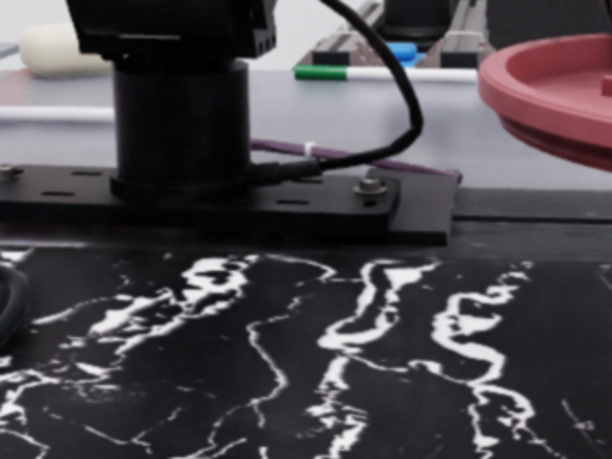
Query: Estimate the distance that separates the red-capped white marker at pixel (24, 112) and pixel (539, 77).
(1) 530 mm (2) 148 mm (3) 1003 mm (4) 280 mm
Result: (1)
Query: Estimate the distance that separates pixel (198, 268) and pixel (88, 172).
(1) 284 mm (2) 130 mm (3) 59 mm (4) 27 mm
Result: (2)
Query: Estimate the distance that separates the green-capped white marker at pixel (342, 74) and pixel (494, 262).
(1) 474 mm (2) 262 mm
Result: (1)
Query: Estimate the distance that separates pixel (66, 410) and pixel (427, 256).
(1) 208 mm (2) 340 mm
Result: (1)
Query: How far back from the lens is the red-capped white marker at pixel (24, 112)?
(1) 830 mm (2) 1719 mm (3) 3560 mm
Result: (1)
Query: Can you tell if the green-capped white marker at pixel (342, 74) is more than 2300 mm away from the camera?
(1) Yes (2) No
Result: (2)
